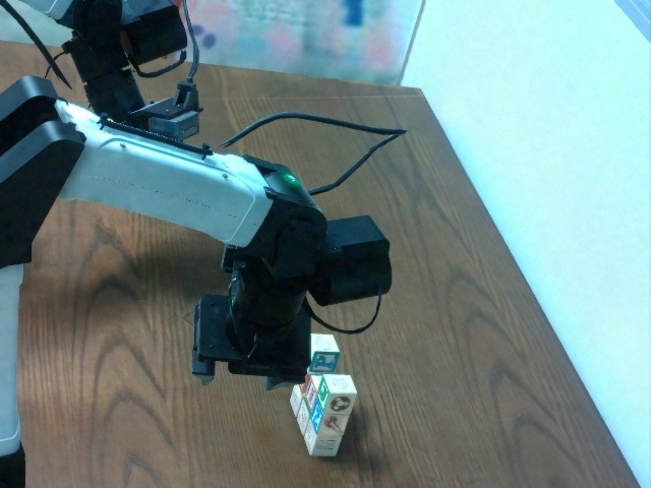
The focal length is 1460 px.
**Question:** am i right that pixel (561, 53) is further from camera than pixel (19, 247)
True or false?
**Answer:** true

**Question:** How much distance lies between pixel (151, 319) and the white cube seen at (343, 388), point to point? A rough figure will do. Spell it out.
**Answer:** twenty-eight centimetres

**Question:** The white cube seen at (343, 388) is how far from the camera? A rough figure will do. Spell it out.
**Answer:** one hundred fifty-one centimetres

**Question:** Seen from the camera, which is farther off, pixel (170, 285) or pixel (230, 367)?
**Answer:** pixel (170, 285)

